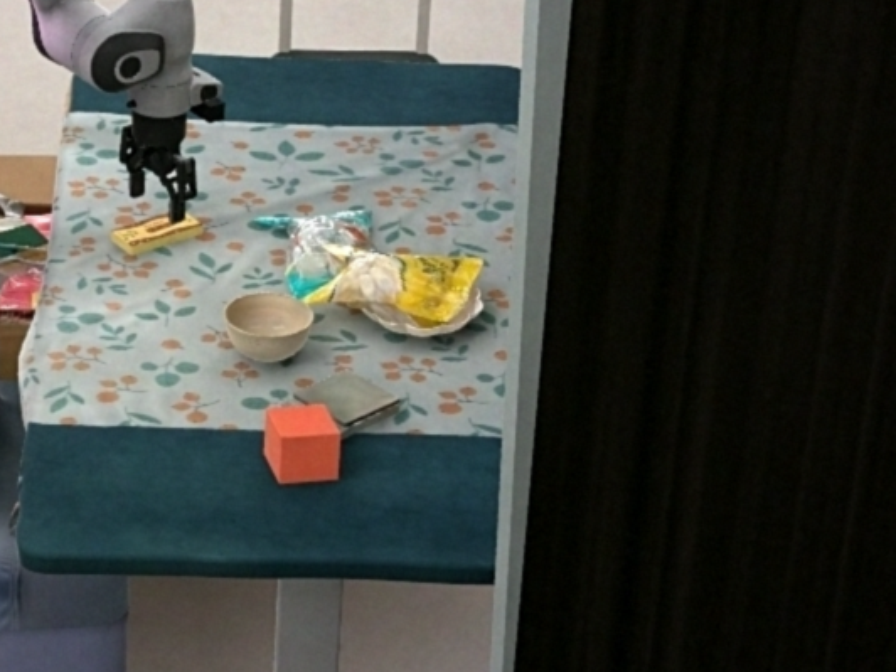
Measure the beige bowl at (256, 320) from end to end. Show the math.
Actual size ~ 11.0 cm
Endpoints: (226, 327), (311, 327)
Size in the image = 311 - 226 = 85 px
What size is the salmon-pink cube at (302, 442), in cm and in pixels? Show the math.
Actual size ~ 9.5 cm
Endpoints: (302, 405), (302, 481)
Size in the image = 481 - 405 = 76 px
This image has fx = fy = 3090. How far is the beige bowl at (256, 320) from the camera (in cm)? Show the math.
Distance from the camera = focal length * actual size / size in the image = 3090 * 11.0 / 85 = 399.9 cm
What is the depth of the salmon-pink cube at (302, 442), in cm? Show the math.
Distance from the camera = focal length * actual size / size in the image = 3090 * 9.5 / 76 = 386.2 cm
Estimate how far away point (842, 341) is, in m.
3.510
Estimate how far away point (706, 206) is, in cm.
339.7
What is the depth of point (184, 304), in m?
4.158
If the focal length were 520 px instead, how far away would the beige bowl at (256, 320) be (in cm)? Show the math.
Distance from the camera = focal length * actual size / size in the image = 520 * 11.0 / 85 = 67.3 cm
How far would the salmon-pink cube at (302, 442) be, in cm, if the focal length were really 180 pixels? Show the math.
Distance from the camera = focal length * actual size / size in the image = 180 * 9.5 / 76 = 22.5 cm
